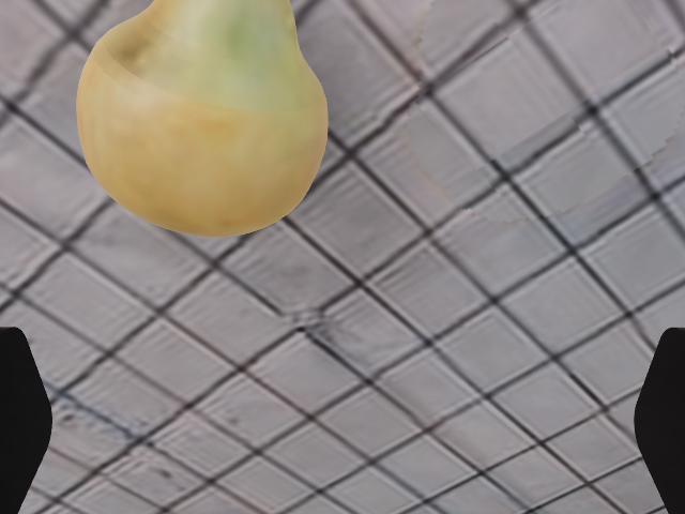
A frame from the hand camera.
The camera's distance to point (633,508) is greater than its distance to the yellow fruit at (232,80) by 8.1 inches.
The camera sees point (515,187) at a depth of 10.1 inches.
From point (633,508) to the yellow fruit at (232,80) it is 13.4 inches.
